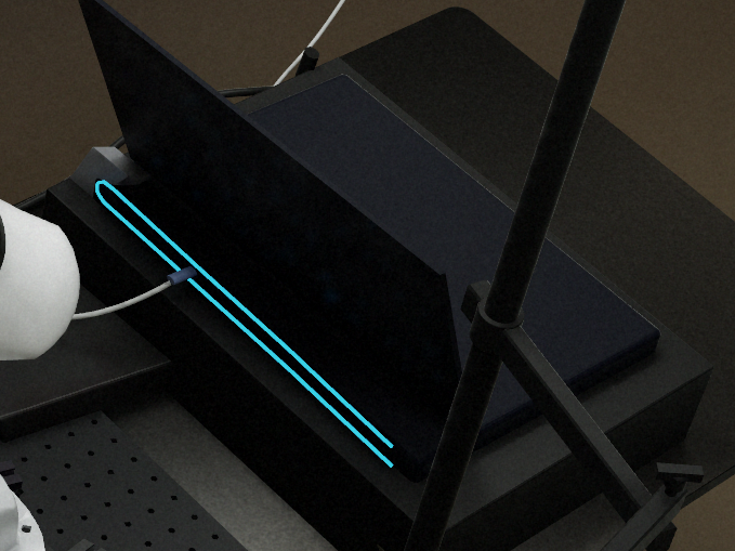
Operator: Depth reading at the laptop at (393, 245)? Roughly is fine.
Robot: 2.1m.
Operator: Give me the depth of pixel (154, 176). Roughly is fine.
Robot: 2.5m.
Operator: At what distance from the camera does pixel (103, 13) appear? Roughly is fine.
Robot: 2.3m.
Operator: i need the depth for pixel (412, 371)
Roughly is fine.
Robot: 2.3m.
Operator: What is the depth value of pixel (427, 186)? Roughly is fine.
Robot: 2.5m.
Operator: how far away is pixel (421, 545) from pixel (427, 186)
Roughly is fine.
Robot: 0.4m.
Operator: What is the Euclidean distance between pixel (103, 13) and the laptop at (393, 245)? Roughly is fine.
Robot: 0.3m.
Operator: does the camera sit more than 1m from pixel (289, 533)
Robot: Yes.
